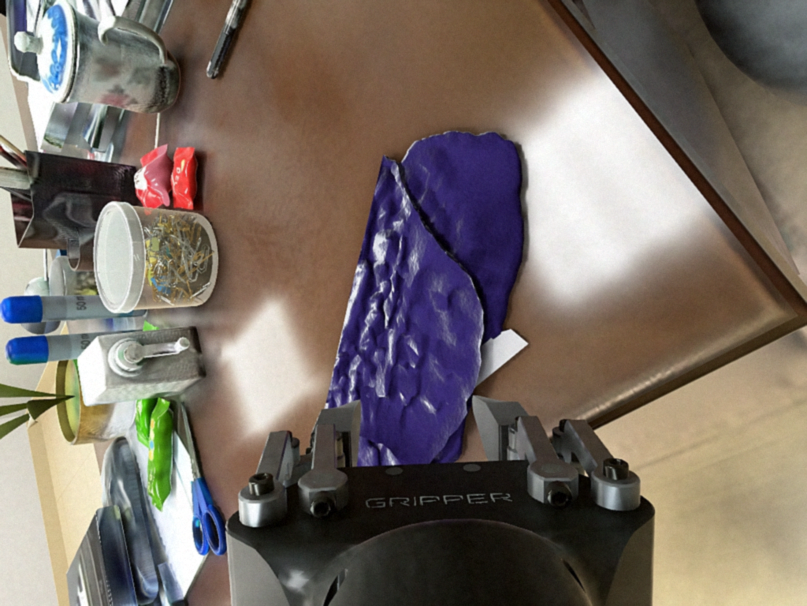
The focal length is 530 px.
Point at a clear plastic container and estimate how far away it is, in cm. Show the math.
Position in the image: (113, 229)
Endpoints: (119, 202), (119, 313)
Span in pixels = 313 - 202 = 111 px
Actual span: about 9.5 cm
Distance = focal length * actual span / span in pixels = 530 * 9.5 / 111 = 45.4 cm
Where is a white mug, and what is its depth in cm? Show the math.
Position in the image: (112, 78)
Endpoints: (77, 56), (178, 67)
Span in pixels = sqrt((178 - 77)^2 + (67 - 56)^2) = 102 px
Actual span: about 9.5 cm
Distance = focal length * actual span / span in pixels = 530 * 9.5 / 102 = 49.4 cm
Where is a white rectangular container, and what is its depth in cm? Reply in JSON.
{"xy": [111, 379], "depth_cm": 46.2}
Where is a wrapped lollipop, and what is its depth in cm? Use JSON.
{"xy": [158, 185], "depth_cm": 52.8}
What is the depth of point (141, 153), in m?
0.610
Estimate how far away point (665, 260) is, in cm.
22.9
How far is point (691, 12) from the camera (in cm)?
89.4
